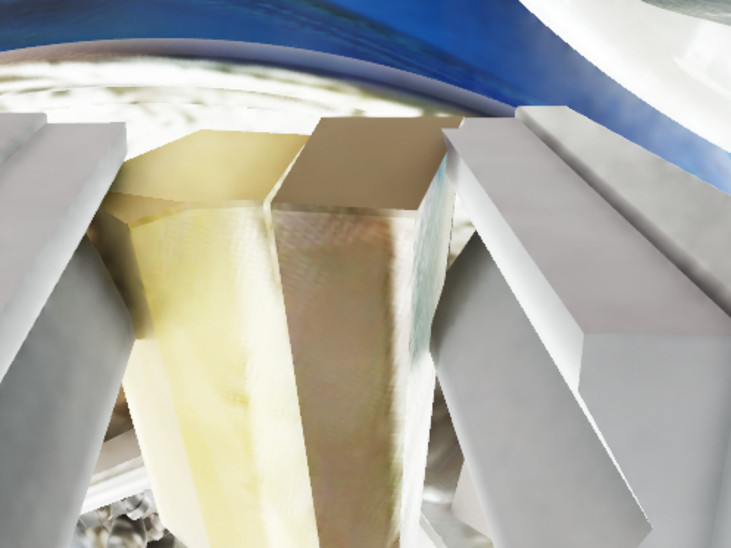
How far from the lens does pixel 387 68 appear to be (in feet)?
1.11

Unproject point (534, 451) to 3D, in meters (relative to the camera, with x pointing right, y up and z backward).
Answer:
(0.011, -0.012, -0.074)

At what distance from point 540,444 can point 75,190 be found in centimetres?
3.6

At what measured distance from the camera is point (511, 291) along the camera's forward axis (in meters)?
0.09

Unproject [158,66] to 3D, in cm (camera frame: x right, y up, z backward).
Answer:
(-6.0, 5.9, -32.6)

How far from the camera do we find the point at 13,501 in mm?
66

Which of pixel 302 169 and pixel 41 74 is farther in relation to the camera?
pixel 41 74

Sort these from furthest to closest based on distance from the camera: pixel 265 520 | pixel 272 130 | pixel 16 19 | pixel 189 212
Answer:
pixel 16 19 → pixel 272 130 → pixel 265 520 → pixel 189 212

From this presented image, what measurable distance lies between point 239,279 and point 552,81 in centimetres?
32.3

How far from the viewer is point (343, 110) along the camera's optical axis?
0.35 meters

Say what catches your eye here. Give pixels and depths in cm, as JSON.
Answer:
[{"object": "yellow brown angular fragment", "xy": [239, 395], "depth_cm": 10.7}]

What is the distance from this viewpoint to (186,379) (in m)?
0.11

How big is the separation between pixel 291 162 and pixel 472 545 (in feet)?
1.19

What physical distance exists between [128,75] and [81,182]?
0.26 metres

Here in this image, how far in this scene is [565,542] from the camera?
6.5cm

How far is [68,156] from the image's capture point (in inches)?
3.56

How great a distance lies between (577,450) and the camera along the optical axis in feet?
0.23

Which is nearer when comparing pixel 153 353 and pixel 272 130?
pixel 153 353
